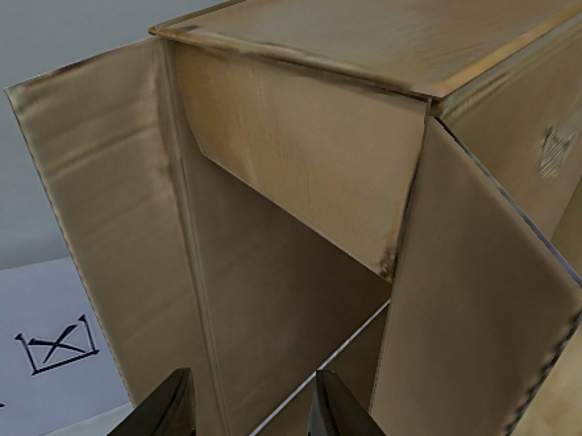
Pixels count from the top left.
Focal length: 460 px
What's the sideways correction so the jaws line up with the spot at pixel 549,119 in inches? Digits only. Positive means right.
4.8
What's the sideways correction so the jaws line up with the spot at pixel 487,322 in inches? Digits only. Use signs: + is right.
1.9
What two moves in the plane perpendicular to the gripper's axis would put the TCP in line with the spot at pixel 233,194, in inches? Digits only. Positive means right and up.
-0.6, -0.6
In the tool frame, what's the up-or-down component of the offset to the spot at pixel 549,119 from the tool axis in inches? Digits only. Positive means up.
1.3
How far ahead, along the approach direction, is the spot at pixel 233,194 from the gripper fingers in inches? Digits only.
6.6
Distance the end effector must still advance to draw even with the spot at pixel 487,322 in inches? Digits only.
0.3
